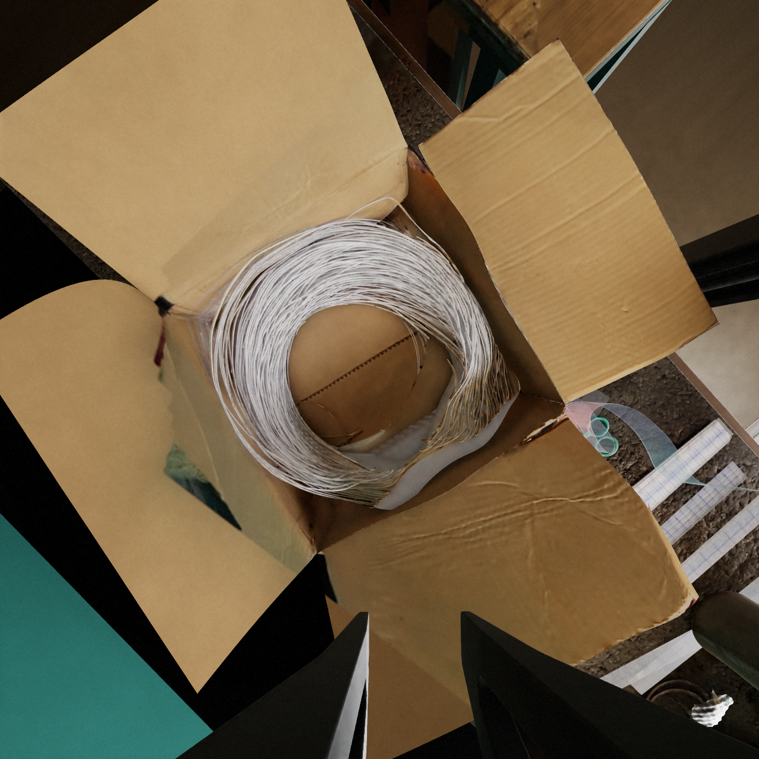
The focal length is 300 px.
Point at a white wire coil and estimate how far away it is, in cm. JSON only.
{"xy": [284, 303], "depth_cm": 36.3}
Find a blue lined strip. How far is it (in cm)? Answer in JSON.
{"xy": [698, 567], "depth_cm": 39.1}
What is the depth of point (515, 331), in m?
0.307
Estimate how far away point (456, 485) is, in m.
0.291
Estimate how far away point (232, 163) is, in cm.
27.1
